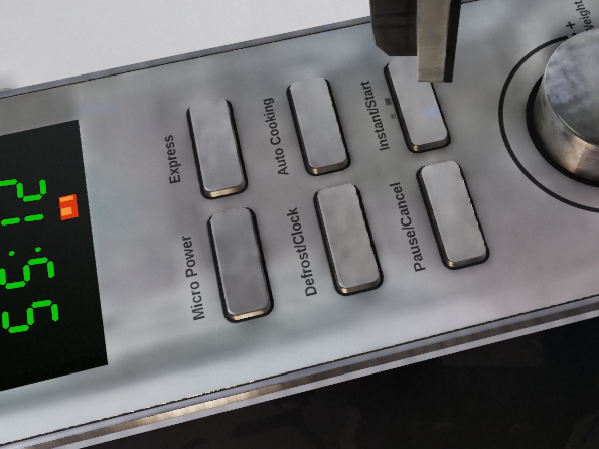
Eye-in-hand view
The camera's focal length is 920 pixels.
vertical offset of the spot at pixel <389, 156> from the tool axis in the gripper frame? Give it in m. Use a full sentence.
In the wrist view, the vertical jog that puts the tool tip in line with the spot at pixel <389, 156> is 0.012 meters down.

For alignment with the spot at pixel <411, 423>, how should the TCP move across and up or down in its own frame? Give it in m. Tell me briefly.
Go 0.033 meters left and 0.066 meters down.

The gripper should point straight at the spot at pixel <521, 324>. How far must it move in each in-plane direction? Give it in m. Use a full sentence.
Depth aside, aligning with the spot at pixel <521, 324> needs a move of 0.011 meters left and 0.047 meters down.

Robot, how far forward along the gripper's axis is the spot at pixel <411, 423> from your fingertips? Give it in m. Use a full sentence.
The axial distance from the jaws to the spot at pixel <411, 423> is 0.020 meters.

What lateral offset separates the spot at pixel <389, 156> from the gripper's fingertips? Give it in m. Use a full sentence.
The arm's lateral step to align the jaws with the spot at pixel <389, 156> is 0.037 meters left.

